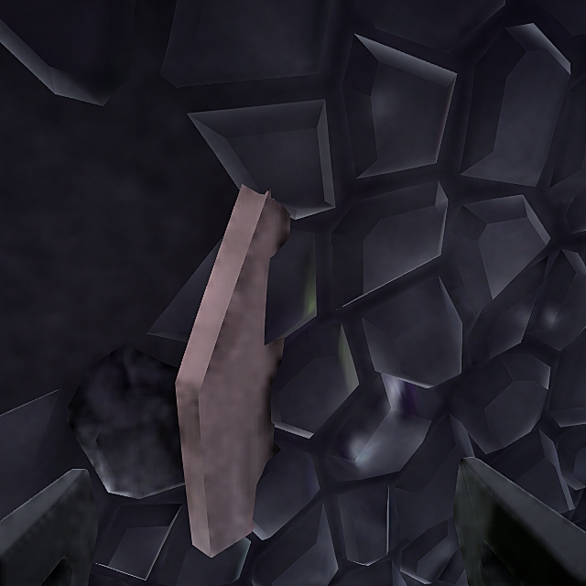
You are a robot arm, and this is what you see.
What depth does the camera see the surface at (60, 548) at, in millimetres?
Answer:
95mm.
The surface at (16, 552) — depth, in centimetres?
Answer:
8.0cm.
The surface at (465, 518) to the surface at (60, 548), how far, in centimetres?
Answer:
6.8cm.
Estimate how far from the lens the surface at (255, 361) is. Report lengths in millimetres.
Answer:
164mm.
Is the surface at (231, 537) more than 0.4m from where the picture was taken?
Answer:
No.
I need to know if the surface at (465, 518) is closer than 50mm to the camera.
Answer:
No.
